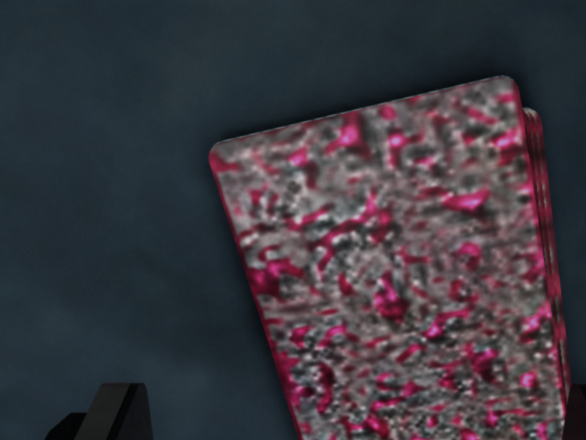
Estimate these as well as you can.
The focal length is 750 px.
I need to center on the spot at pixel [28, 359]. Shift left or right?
left
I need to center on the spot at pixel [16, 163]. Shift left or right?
left
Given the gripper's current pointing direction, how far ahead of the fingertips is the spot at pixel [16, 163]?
about 2.7 centimeters
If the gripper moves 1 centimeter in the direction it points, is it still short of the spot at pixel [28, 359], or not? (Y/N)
Y
